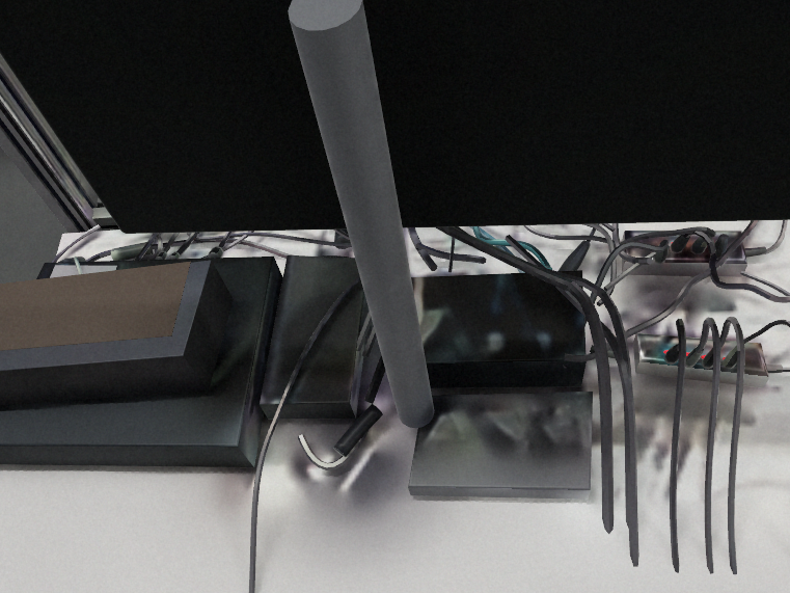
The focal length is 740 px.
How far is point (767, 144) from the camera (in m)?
0.387
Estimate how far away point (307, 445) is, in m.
0.665
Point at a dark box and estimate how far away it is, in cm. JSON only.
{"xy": [165, 345], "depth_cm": 62.5}
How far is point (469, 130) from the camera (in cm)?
40.7
